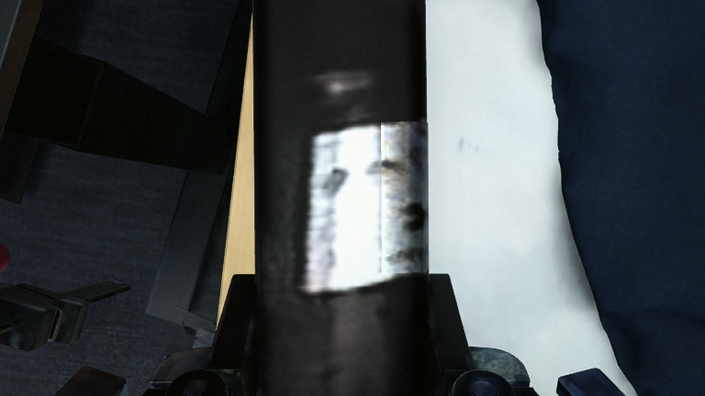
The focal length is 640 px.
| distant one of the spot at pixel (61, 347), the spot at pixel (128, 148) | spot at pixel (61, 347) |
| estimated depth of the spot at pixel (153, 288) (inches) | 42.5 |
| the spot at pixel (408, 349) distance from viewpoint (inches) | 6.2 |
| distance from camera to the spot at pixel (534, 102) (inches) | 8.7 |
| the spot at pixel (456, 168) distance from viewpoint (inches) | 8.6 |
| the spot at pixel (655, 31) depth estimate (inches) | 7.9 |
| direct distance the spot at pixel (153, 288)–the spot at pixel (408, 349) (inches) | 39.1 |
